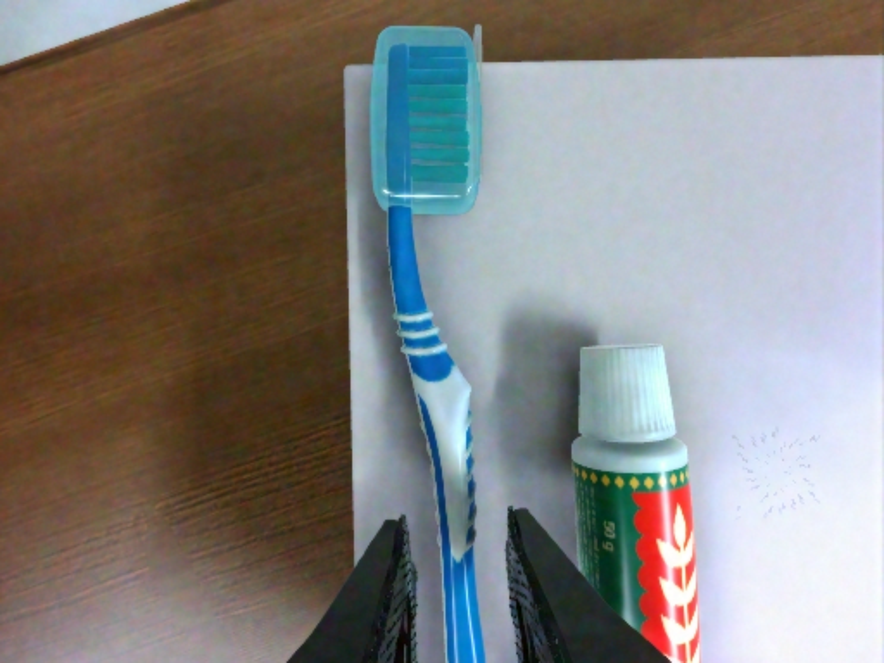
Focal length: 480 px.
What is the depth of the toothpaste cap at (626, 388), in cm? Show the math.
Real size ≈ 1.8 cm
Opposite edges: (626, 344), (626, 441)
Size in the image = 441 - 344 = 97 px
Depth = focal length * real size / size in the image = 480 * 1.8 / 97 = 8.9 cm
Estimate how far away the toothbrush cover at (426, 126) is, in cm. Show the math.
Real size ≈ 3.6 cm
Opposite edges: (426, 26), (426, 213)
Size in the image = 213 - 26 = 187 px
Depth = focal length * real size / size in the image = 480 * 3.6 / 187 = 9.2 cm
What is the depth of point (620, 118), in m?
0.109
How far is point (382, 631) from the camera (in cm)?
5.4
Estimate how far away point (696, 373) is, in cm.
10.8
